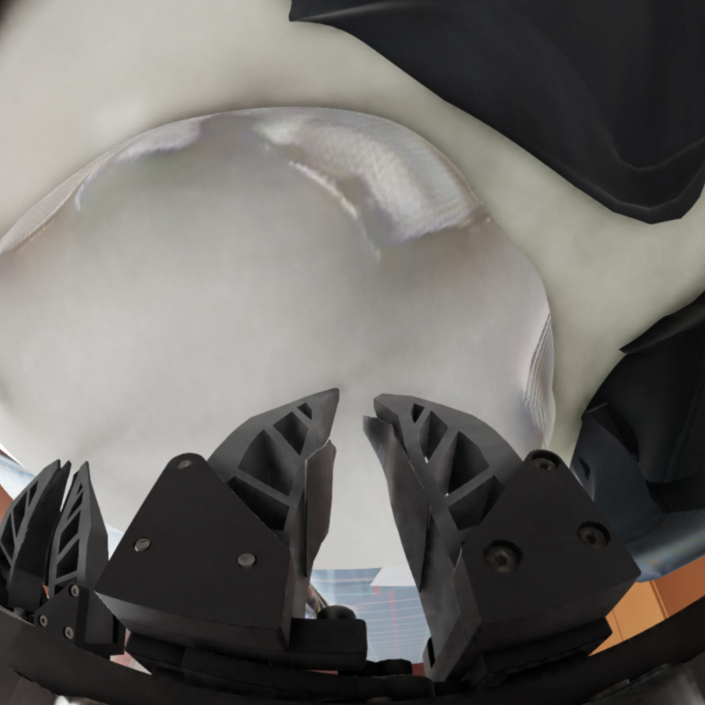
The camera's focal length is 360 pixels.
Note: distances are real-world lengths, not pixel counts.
distance between the spot at (106, 175) and the spot at (179, 396): 8.1 centimeters
the spot at (179, 396) z-depth: 12.1 centimeters
distance from the spot at (12, 282) to the spot at (297, 284): 11.2 centimeters
the spot at (106, 175) distance from viewpoint: 7.9 centimeters
the spot at (199, 339) camera range: 10.5 centimeters
the spot at (297, 284) z-depth: 9.6 centimeters
